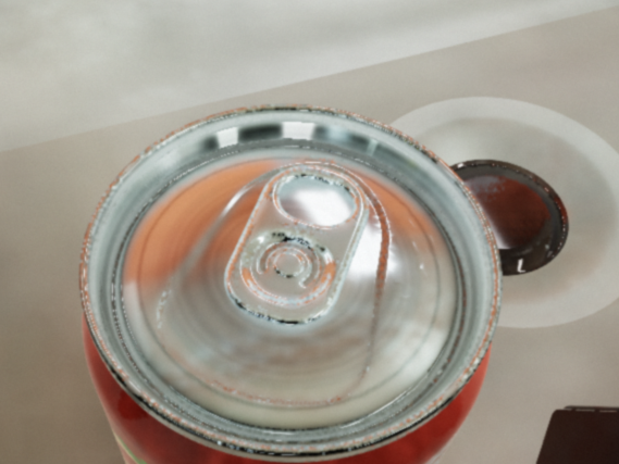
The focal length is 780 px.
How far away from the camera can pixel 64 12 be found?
0.840 ft

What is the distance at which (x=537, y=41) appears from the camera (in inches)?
11.35

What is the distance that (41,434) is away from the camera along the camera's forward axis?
189mm

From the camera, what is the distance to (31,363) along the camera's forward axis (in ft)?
0.659

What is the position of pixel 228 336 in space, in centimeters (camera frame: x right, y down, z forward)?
(-1.0, 1.3, 9.5)

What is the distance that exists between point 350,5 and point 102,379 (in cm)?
21.4

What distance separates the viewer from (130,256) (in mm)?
102

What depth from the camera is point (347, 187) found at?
0.356 ft

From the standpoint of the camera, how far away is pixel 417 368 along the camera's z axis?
3.75 inches

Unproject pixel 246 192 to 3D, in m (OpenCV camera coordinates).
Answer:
(-0.009, -0.005, 0.109)

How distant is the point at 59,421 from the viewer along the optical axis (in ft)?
0.629

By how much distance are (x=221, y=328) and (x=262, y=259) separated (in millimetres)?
11

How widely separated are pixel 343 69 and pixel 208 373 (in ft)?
0.648

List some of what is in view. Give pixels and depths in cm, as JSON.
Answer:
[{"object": "red can", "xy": [331, 328], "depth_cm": 9.7}]
